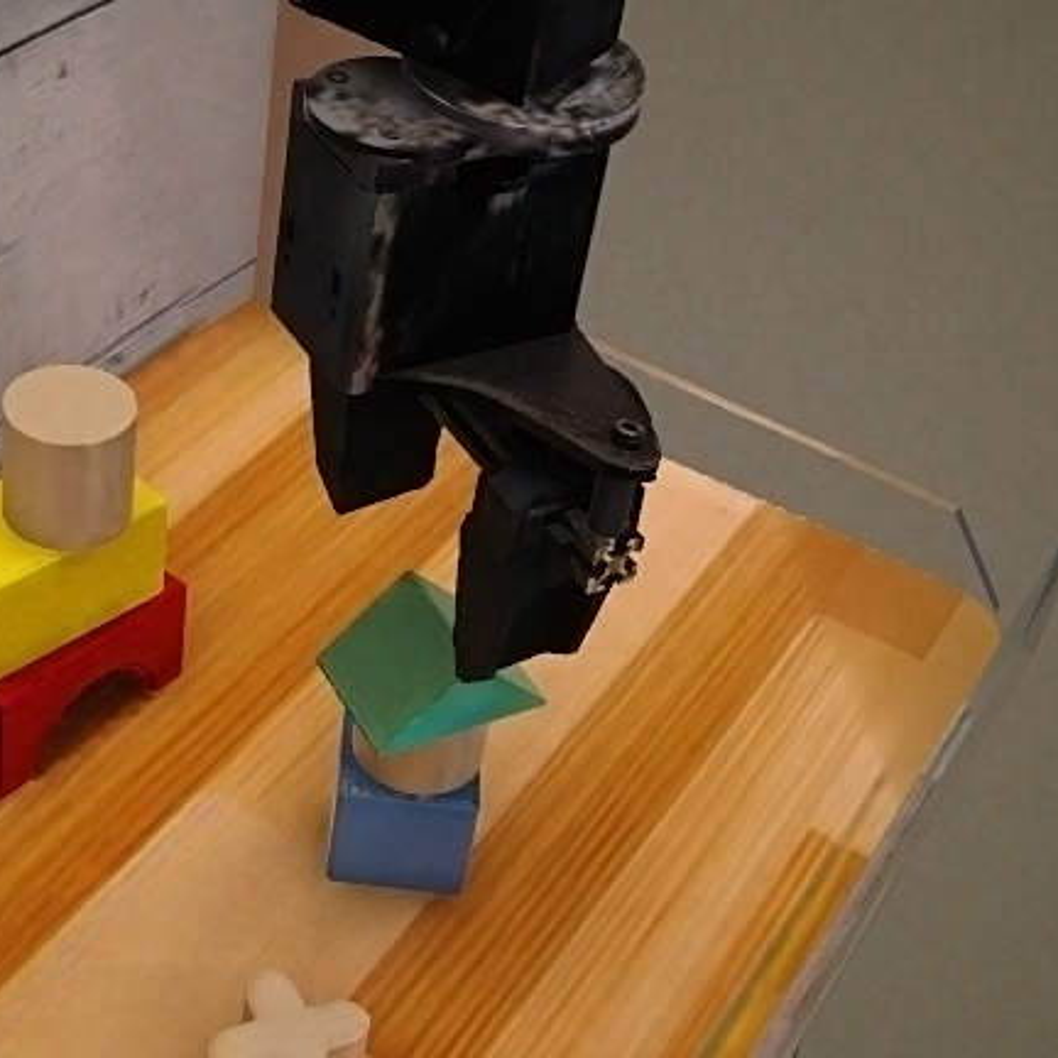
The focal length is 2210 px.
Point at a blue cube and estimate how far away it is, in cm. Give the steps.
Pixel: (429, 848)
Opposite edges: (333, 795), (477, 814)
Apparent span = √((477 − 333)² + (814 − 795)²) = 145 px
Actual span ≈ 3.1 cm
Depth = focal length × actual span / apparent span = 2210 × 3.1 / 145 = 47.2 cm
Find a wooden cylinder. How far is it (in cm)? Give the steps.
Pixel: (79, 493)
Opposite edges: (69, 365), (69, 551)
Apparent span = 551 − 365 = 186 px
Actual span ≈ 4.0 cm
Depth = focal length × actual span / apparent span = 2210 × 4.0 / 186 = 47.5 cm
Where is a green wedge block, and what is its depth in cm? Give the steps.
Pixel: (395, 667)
Opposite edges: (359, 614), (466, 729)
Apparent span = √((466 − 359)² + (729 − 614)²) = 157 px
Actual span ≈ 3.2 cm
Depth = focal length × actual span / apparent span = 2210 × 3.2 / 157 = 45.0 cm
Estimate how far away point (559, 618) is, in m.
0.411
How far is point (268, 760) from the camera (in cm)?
51.6
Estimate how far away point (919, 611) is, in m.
0.589
